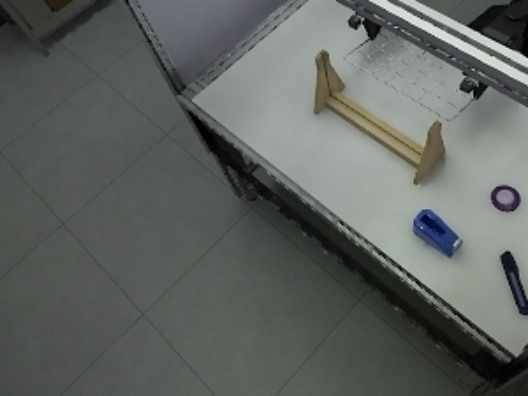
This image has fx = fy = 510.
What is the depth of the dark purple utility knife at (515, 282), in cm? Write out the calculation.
Physical size: about 14.3 cm
Edge pixels: (505, 252), (526, 315)
Size in the image = sqrt((526 - 505)^2 + (315 - 252)^2) = 66 px
Depth = focal length * physical size / size in the image = 510 * 14.3 / 66 = 110.5 cm
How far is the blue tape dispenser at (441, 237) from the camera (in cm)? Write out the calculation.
Physical size: about 12.0 cm
Edge pixels: (416, 216), (457, 250)
Size in the image = sqrt((457 - 416)^2 + (250 - 216)^2) = 53 px
Depth = focal length * physical size / size in the image = 510 * 12.0 / 53 = 115.5 cm
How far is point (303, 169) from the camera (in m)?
1.359
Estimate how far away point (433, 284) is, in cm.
116.8
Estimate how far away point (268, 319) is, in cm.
193.9
